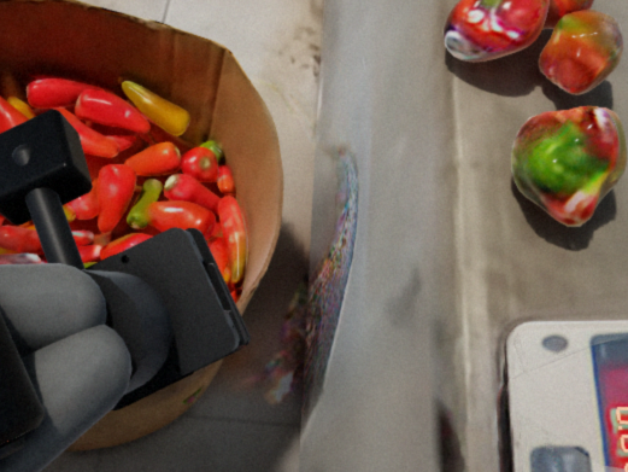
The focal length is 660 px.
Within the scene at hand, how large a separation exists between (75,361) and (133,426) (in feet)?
1.531

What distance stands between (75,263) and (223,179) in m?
0.473

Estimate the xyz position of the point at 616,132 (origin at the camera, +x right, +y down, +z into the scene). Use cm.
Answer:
(18.0, -6.2, 38.8)

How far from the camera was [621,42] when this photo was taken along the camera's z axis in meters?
0.446

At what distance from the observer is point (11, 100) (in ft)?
2.301

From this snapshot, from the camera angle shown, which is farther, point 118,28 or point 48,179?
point 118,28

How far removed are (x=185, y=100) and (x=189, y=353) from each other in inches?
19.19

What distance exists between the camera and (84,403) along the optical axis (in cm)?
23.7

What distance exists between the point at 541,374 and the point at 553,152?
131 mm

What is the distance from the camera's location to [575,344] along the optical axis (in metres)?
0.344

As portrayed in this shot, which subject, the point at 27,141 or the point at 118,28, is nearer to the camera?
the point at 27,141

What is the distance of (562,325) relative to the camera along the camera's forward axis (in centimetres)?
35.2

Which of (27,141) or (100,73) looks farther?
(100,73)

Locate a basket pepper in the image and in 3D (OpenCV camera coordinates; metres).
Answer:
(176, 120), at (-0.149, -0.126, 0.723)

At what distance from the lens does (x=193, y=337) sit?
1.019 ft

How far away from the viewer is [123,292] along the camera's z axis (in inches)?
10.55

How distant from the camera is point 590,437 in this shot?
0.320 metres

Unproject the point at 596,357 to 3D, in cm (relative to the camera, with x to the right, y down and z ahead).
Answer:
(14.4, 6.2, 33.4)
